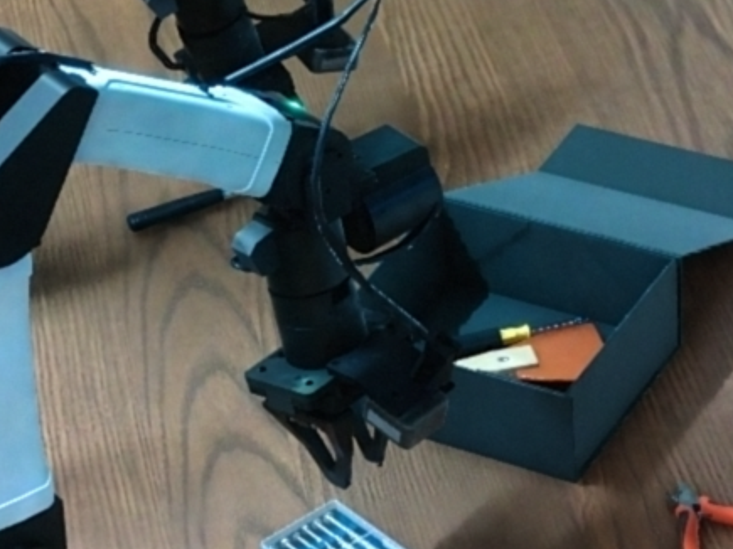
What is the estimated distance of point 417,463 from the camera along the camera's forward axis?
2384mm

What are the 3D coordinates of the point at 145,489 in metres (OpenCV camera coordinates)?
(-0.159, 0.155, 2.379)

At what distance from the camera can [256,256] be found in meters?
2.135

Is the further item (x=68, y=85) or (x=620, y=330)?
(x=620, y=330)

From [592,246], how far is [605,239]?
13 mm

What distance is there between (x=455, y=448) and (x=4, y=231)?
0.559m

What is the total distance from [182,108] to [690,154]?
0.766 meters

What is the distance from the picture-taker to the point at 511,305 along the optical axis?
99.43 inches

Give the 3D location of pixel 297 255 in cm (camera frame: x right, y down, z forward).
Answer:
(-4.5, -1.3, 214.0)

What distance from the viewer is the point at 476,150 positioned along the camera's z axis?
271.0 centimetres

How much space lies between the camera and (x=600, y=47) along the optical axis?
282.7 centimetres

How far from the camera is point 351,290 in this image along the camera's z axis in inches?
85.56

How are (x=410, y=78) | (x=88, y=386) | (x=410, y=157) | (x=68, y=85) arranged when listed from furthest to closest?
(x=410, y=78) → (x=88, y=386) → (x=410, y=157) → (x=68, y=85)

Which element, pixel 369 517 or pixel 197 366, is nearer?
pixel 369 517

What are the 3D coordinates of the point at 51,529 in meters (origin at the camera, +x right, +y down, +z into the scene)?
(-0.199, 0.162, 2.088)

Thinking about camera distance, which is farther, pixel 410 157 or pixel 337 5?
pixel 337 5

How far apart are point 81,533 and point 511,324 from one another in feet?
1.251

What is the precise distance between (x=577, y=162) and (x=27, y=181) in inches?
33.06

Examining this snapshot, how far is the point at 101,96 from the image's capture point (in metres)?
1.958

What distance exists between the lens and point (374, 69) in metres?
2.820

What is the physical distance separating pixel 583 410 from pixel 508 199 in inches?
9.73

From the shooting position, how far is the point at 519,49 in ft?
9.292

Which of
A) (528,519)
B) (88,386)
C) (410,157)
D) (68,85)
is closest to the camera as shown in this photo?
(68,85)
